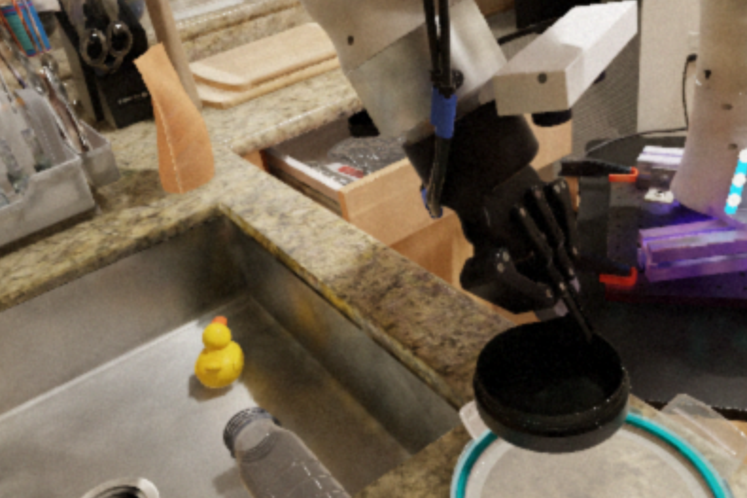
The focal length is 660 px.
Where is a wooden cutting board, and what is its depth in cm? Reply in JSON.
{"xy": [312, 48], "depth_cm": 136.7}
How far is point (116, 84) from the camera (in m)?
1.213
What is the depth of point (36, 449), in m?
0.779
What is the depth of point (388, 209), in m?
0.995
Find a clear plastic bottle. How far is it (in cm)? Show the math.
Position in the image: (278, 487)
Endpoints: (245, 489), (306, 447)
Apparent size = sqrt((306 - 245)**2 + (489 - 447)**2) = 74 px
True size ~ 6.8 cm
Distance from the camera = focal length * true size / apparent size = 660 * 6.8 / 74 = 60.6 cm
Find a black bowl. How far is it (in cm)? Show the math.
Position in the image: (519, 398)
Endpoints: (472, 388), (629, 388)
Apparent size = 629 - 472 = 157 px
True size ~ 9.4 cm
Distance from the camera = focal length * true size / apparent size = 660 * 9.4 / 157 = 39.5 cm
